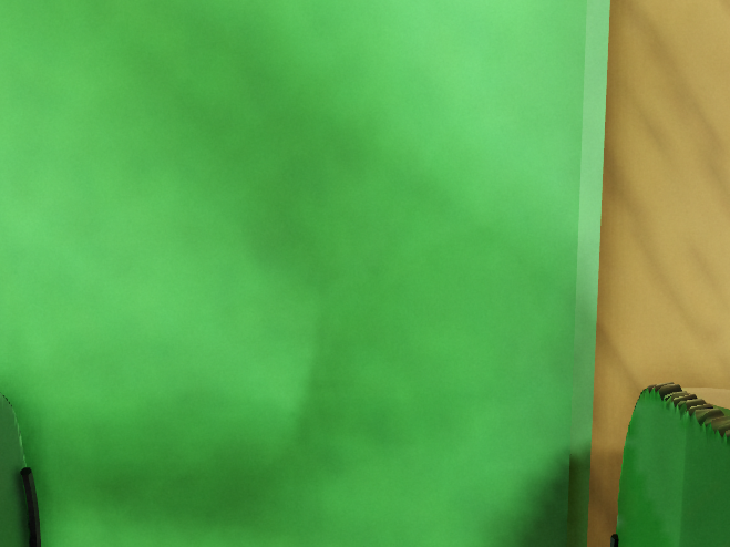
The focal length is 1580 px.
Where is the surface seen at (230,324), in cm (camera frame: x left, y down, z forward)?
(0.6, 0.2, 7.6)

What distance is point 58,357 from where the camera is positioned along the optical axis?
3.05 inches

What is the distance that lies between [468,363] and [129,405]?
1.7cm

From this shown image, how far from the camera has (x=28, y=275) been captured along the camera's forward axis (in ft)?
0.250

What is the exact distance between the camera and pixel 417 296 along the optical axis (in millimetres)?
75

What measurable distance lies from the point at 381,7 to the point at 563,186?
0.012 m

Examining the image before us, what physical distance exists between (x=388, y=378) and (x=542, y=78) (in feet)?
0.054

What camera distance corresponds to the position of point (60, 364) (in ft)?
0.255

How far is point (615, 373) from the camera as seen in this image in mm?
82

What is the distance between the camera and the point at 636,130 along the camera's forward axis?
0.253ft

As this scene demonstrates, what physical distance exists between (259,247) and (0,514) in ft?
0.055

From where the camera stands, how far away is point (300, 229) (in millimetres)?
74

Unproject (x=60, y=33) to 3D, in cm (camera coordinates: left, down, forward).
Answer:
(1.4, -1.1, 7.2)

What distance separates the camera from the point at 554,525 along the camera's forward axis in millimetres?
79

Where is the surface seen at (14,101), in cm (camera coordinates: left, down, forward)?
(1.6, -0.8, 7.3)

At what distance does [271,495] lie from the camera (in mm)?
79
